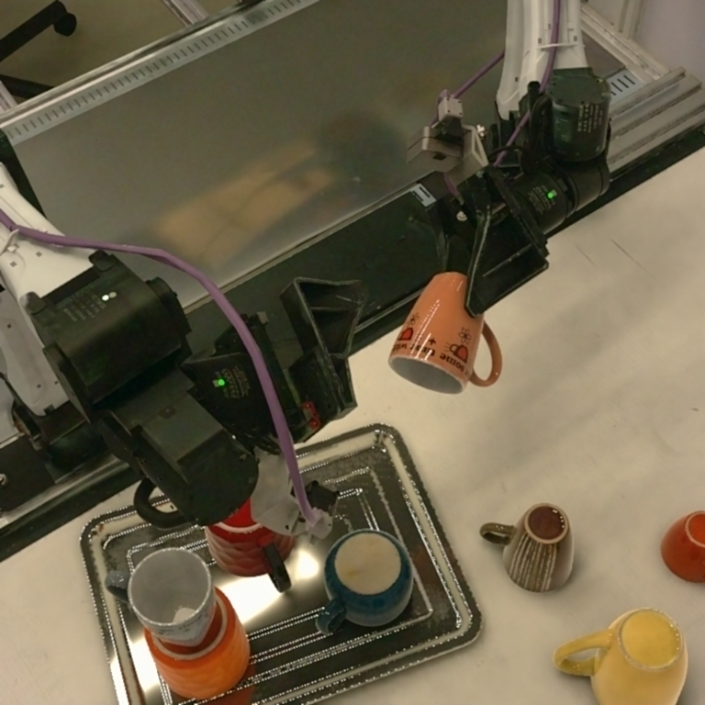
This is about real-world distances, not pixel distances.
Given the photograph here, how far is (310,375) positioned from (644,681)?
431mm

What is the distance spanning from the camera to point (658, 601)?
111.4cm

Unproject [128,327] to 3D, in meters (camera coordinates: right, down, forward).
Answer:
(-0.137, -0.015, 0.696)

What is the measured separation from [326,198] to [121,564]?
521mm

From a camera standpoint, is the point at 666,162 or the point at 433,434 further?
the point at 666,162

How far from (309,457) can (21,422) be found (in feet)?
0.970

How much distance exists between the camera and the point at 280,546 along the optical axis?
1118 mm

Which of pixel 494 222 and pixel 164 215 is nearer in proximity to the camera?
pixel 494 222

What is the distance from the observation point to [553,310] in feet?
4.302

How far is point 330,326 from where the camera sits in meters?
0.822

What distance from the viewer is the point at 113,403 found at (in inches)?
28.49

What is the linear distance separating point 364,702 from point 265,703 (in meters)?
0.093

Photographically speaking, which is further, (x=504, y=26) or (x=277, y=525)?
(x=504, y=26)

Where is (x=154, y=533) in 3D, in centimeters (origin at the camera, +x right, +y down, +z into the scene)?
(-20.4, 18.7, 117.4)

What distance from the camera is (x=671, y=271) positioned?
1.336 m

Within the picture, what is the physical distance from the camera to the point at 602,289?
4.347 feet

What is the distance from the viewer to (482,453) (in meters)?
1.212

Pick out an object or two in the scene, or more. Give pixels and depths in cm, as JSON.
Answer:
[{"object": "brown mug", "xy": [548, 549], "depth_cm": 106.2}, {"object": "blue grey mug", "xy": [184, 577], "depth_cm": 100.9}, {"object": "yellow mug", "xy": [648, 650], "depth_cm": 98.4}, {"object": "pink mug", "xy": [430, 353], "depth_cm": 93.4}]
